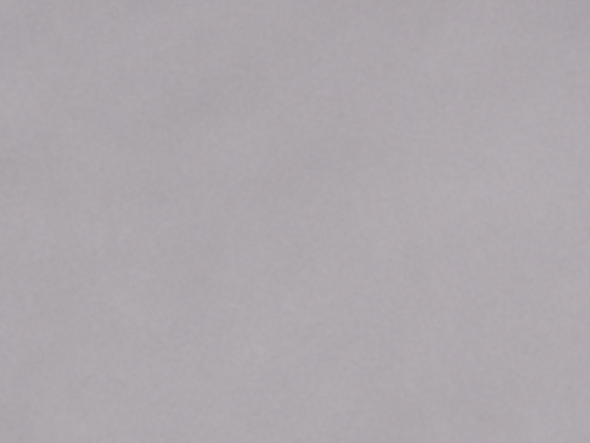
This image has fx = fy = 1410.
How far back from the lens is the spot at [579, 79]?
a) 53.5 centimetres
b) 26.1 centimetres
b
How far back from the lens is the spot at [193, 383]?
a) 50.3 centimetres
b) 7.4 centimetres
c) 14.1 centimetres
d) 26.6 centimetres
d
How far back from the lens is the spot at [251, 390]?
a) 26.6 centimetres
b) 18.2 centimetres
a
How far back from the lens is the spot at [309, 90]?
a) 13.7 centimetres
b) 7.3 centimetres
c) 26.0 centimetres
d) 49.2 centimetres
c
